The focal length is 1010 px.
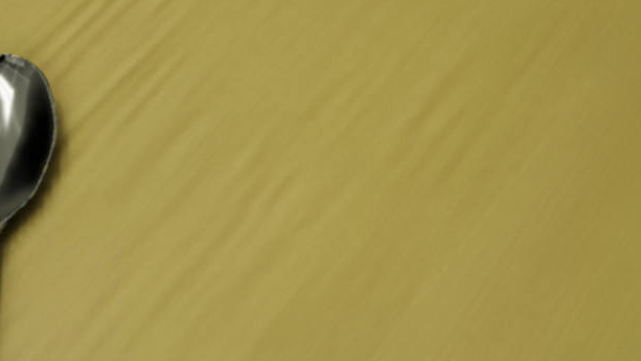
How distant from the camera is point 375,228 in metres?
0.22

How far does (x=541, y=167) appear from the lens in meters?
0.24

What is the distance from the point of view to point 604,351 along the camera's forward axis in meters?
0.21

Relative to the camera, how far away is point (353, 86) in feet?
0.80

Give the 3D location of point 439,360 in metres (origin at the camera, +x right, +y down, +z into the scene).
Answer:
(0.024, 0.037, 0.208)

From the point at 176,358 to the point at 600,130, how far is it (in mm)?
113

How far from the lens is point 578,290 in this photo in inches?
8.66

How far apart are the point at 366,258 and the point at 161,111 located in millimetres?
60

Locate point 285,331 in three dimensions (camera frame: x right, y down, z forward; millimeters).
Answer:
(-7, 31, 208)

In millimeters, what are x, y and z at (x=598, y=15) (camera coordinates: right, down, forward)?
(68, -41, 263)

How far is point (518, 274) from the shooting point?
8.69 inches

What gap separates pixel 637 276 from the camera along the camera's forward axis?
0.22m

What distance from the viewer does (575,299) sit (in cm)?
21.9

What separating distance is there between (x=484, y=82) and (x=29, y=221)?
112 mm

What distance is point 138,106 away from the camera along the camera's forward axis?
235mm
